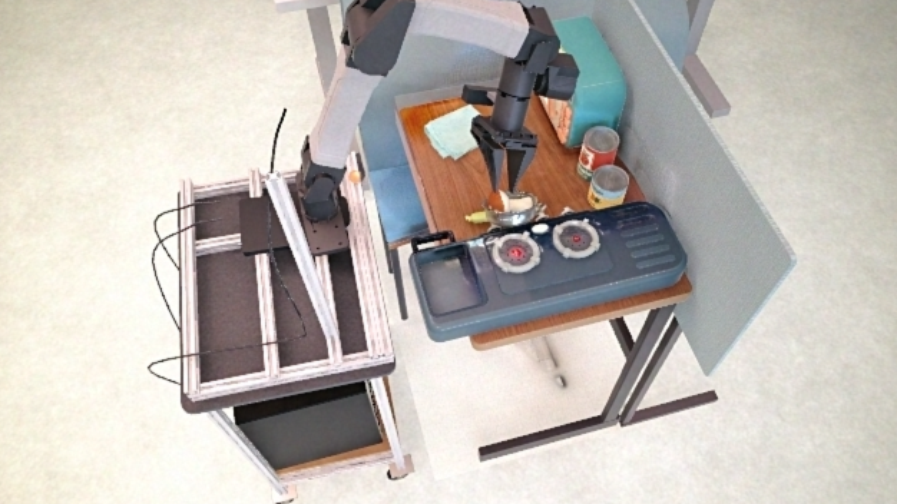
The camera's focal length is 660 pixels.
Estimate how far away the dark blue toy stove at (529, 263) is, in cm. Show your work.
Physical span ≈ 47.0 cm
Edge pixels: (415, 292), (673, 229)
Span in the image = √((673 − 415)² + (292 − 229)²) = 266 px
Depth = focal length × physical span / span in the image = 660 × 47.0 / 266 = 116.6 cm
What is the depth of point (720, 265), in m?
1.065
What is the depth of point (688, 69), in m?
2.399
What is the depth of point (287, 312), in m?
1.170
